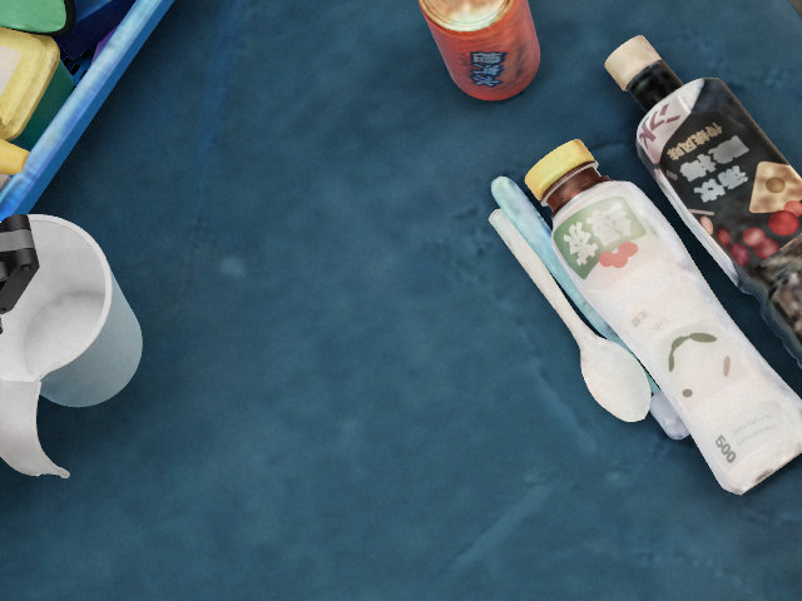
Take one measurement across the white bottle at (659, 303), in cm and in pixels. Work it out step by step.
Physical size ≈ 20.2 cm
Opposite edges: (565, 173), (779, 468)
Apparent size = √((779 - 565)² + (468 - 173)²) = 364 px
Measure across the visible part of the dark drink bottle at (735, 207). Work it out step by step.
Physical size ≈ 6.8 cm
Opposite edges: (698, 237), (790, 164)
Apparent size = √((790 - 698)² + (237 - 164)²) = 117 px
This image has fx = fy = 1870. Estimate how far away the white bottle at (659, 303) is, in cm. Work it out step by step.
Distance = focal length · physical size / apparent size = 1870 · 20.2 / 364 = 103.8 cm
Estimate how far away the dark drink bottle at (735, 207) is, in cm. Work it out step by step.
Distance = focal length · physical size / apparent size = 1870 · 6.8 / 117 = 108.7 cm
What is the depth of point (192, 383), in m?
1.103
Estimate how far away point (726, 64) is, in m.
1.108
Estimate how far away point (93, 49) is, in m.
1.143
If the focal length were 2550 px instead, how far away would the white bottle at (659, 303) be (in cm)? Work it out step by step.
Distance = focal length · physical size / apparent size = 2550 · 20.2 / 364 = 141.5 cm
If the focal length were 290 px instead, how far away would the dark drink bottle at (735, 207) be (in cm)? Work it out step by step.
Distance = focal length · physical size / apparent size = 290 · 6.8 / 117 = 16.9 cm
